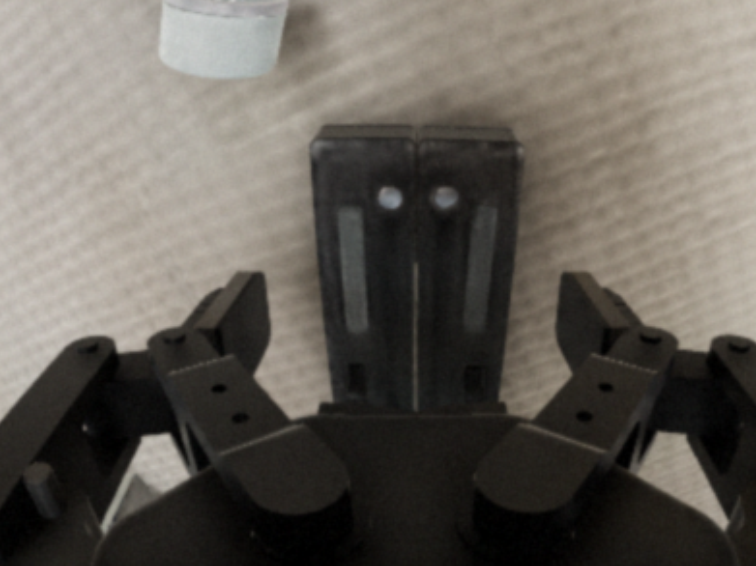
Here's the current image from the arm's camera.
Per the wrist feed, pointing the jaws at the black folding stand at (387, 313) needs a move down.
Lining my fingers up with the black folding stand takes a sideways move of 0.3 inches to the left.
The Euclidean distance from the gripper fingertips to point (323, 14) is 3.4 inches.
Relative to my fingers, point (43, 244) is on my left.
